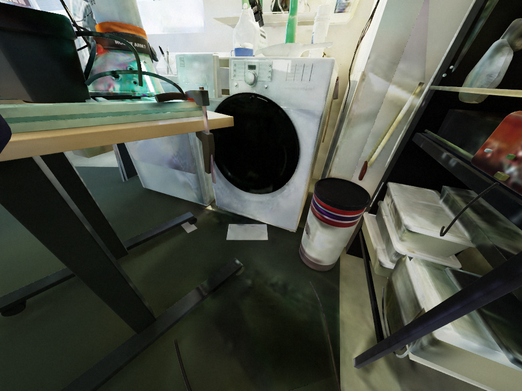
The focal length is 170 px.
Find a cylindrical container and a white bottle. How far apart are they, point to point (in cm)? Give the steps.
Cylindrical container: pixel (324, 229), depth ≈ 82.9 cm
White bottle: pixel (317, 30), depth ≈ 82.9 cm
Gap in the image plane ≈ 99.8 cm
Depth gap = 82.9 − 82.9 = 0.0 cm
Straight-line distance = √(gap in the image plane² + depth gap²) = √(99.8² + 0.0²) = 99.8 cm
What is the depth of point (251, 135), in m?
0.852
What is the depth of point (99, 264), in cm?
44.9
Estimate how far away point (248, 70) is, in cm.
74.7
